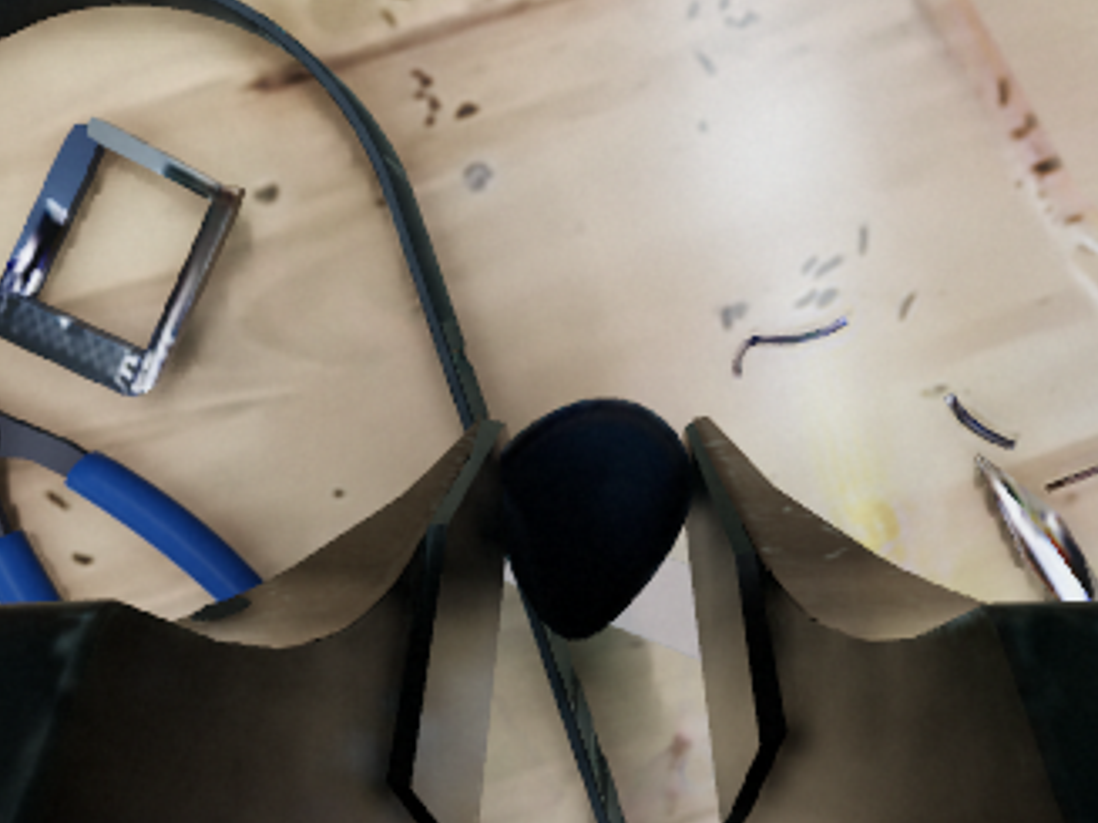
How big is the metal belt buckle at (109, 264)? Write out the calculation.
True size ≈ 5.9 cm
Opposite edges: (63, 366), (163, 151)
Apparent size = sqrt((163 - 63)^2 + (366 - 151)^2) = 237 px
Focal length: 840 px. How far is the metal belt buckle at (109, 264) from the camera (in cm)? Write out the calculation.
Depth = focal length * true size / apparent size = 840 * 5.9 / 237 = 20.9 cm
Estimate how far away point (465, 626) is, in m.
0.109
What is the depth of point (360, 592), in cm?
8.2
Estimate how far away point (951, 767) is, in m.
0.043
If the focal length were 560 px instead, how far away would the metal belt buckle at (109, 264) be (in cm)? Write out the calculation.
Depth = focal length * true size / apparent size = 560 * 5.9 / 237 = 13.9 cm
